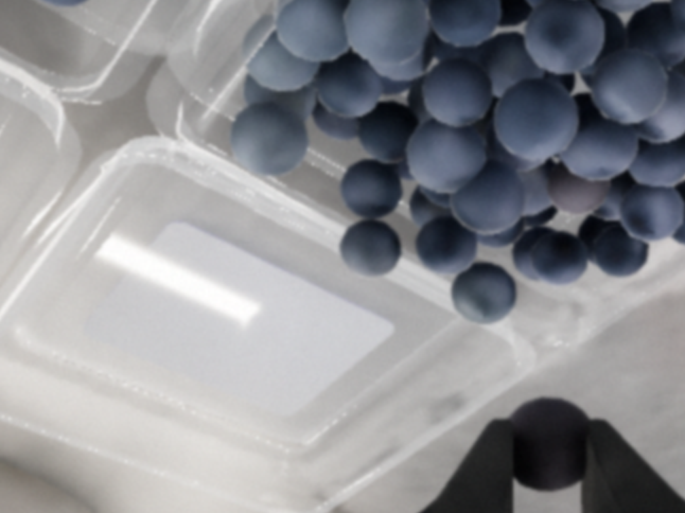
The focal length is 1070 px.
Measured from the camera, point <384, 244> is 21.8 cm away.
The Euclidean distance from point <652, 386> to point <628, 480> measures 19.8 cm.
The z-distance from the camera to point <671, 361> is 29.5 cm.
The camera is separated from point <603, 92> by 18.0 cm.
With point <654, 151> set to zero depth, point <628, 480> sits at -8.5 cm.
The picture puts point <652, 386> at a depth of 30.4 cm.
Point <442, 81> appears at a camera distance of 19.4 cm.
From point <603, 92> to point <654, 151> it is 2.7 cm.
